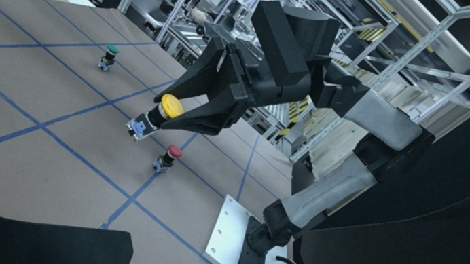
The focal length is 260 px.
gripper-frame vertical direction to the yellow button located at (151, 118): Down
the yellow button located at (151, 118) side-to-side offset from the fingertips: 9 cm to the left
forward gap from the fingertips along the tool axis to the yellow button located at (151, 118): 26 cm
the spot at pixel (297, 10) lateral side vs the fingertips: Right
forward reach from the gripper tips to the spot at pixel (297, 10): 29 cm
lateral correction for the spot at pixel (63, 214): Left
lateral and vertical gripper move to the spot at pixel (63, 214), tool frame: 27 cm to the left, 19 cm down
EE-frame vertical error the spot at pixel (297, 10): 11 cm up
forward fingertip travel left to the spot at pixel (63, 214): 28 cm
